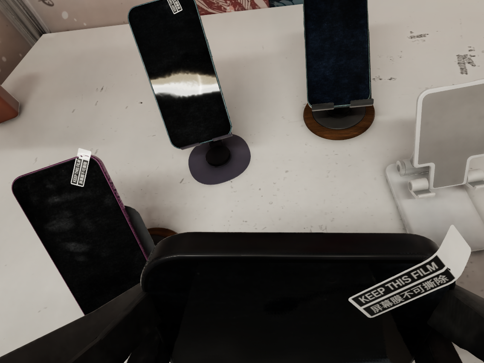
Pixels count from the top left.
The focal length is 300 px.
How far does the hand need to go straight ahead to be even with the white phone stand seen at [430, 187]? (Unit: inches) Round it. The approach-axis offset between the TCP and the white phone stand seen at [430, 187] is 7 inches.
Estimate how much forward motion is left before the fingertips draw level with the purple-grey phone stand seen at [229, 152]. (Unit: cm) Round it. Looking down the gripper's axis, the fingertips are behind the purple-grey phone stand seen at [229, 152] by 31 centimeters.
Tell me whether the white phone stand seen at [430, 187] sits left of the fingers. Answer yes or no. No
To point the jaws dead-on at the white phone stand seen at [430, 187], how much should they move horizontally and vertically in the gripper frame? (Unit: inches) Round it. To center the white phone stand seen at [430, 187] on the tool axis, the gripper moves 6 inches right and 2 inches down.
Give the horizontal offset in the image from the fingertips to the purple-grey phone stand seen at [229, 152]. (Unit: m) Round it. Centering the tool tip on the purple-grey phone stand seen at [229, 152] calls for a sideways translation of 0.06 meters left.
